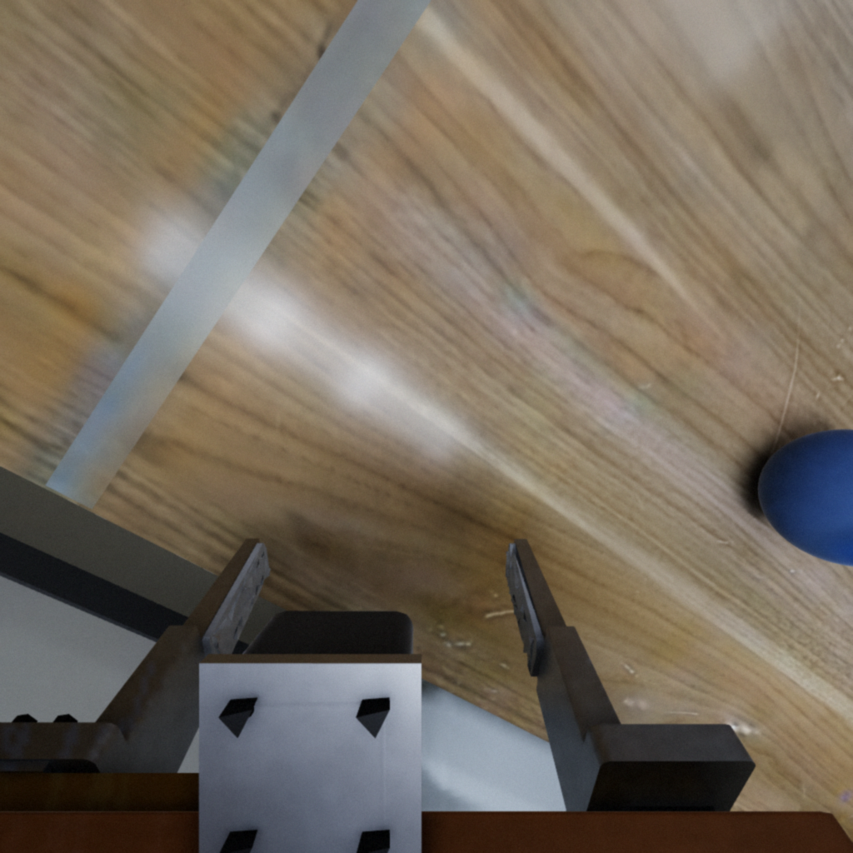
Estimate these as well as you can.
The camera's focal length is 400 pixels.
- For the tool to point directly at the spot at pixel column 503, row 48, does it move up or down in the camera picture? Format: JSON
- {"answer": "up"}
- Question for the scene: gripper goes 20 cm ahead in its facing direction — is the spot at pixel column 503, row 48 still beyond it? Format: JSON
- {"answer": false}
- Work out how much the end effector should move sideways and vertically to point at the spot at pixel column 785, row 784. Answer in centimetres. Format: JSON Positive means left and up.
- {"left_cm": -24.8, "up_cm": -21.8}
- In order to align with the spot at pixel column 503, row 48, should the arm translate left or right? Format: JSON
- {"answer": "right"}
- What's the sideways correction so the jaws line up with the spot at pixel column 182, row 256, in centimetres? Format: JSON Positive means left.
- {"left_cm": 7.3}
